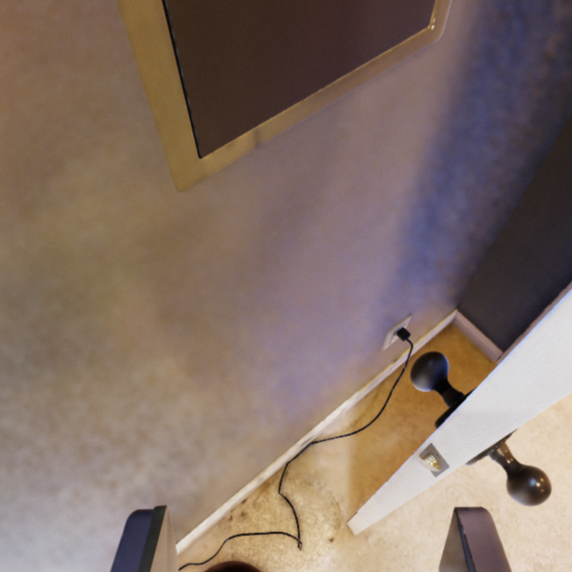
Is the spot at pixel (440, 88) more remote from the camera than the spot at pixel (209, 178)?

yes

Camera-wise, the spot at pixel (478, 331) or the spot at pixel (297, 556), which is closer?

the spot at pixel (297, 556)

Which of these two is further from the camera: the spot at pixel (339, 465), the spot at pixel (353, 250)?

the spot at pixel (339, 465)

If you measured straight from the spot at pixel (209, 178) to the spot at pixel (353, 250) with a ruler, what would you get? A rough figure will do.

0.3 metres

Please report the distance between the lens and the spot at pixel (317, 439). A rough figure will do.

1.4 metres

